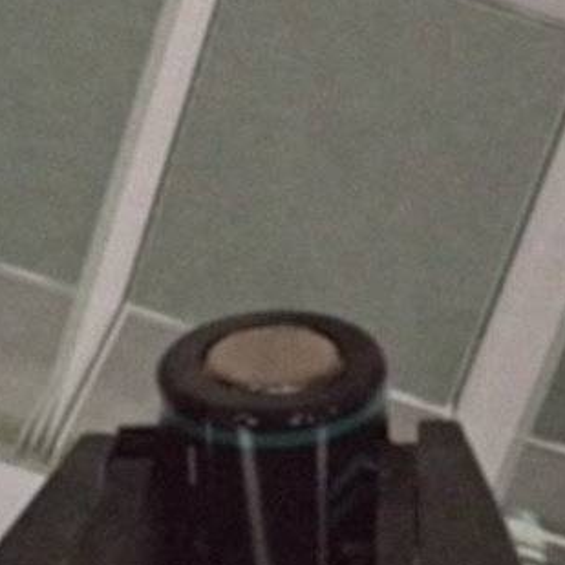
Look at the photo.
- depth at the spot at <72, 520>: 9.0 centimeters
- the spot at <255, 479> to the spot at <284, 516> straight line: 0.3 centimeters
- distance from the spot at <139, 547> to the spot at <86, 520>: 0.4 centimeters
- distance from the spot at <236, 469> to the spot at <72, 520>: 0.9 centimeters
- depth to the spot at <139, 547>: 9.1 centimeters
